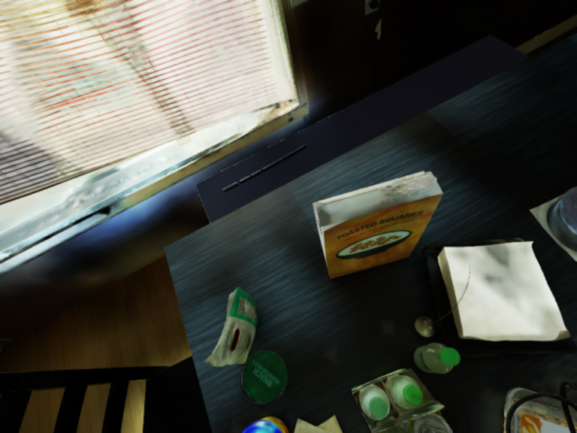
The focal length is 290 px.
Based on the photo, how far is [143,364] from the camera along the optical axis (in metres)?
1.41

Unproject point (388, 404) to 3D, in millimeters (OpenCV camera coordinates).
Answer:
(165, 309, 470)

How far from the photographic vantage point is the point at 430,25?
130.1 centimetres

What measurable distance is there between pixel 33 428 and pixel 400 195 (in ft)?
6.50

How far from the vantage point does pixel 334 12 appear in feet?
3.42

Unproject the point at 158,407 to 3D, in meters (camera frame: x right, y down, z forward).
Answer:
(-0.406, 0.594, 0.889)

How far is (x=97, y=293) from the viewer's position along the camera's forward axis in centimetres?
164.7

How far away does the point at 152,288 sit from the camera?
5.237 feet

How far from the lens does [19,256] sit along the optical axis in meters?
1.20

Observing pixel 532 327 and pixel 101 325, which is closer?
pixel 532 327

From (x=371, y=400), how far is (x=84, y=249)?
4.696 feet

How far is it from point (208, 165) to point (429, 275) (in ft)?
3.37

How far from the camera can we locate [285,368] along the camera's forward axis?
55.6cm

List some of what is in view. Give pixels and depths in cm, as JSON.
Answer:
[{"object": "container lid", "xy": [257, 383], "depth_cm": 55.4}, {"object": "bottle", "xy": [427, 360], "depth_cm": 49.0}, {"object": "cereal box", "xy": [352, 238], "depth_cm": 50.4}]

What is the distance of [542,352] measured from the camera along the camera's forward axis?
0.52m

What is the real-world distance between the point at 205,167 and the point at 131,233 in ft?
1.70

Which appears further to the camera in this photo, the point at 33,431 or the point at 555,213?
the point at 33,431

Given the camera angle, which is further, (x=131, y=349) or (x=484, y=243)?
(x=131, y=349)
